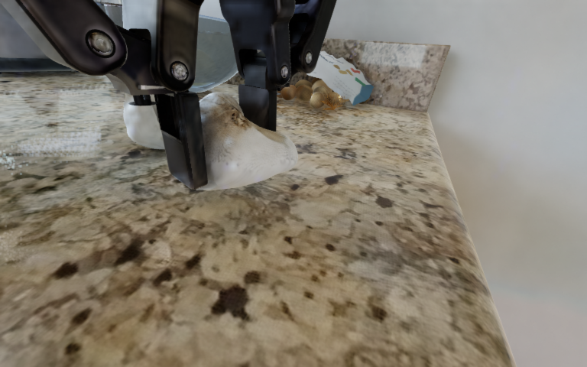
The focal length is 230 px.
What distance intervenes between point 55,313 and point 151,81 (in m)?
0.073

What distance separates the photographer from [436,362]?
6.3 cm

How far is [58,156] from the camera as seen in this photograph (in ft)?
0.503

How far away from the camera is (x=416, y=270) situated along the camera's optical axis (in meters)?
0.091

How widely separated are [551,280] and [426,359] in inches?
25.23

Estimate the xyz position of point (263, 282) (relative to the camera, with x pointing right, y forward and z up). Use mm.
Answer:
(-11, 81, -35)

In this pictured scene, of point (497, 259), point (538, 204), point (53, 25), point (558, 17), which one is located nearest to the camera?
point (53, 25)

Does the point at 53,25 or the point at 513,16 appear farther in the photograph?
the point at 513,16

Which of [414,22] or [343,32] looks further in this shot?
[343,32]

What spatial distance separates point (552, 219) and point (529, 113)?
20.5 cm

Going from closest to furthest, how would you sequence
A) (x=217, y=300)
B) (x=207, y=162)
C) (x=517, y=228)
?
(x=217, y=300) < (x=207, y=162) < (x=517, y=228)

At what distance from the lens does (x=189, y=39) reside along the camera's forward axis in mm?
70

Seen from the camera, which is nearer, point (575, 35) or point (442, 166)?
point (442, 166)

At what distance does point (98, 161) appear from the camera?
151 millimetres

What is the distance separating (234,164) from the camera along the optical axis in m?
0.092

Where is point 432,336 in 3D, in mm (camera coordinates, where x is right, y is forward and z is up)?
(42, 69, -46)

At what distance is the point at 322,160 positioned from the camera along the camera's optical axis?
182mm

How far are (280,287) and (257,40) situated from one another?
98 mm

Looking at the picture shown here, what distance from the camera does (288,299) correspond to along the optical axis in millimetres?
76

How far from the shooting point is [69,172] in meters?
0.136

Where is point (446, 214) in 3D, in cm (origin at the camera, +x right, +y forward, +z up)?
(8.4, 12.7, -1.7)

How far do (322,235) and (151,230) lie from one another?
0.074m

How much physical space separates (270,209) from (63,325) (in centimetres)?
8.0
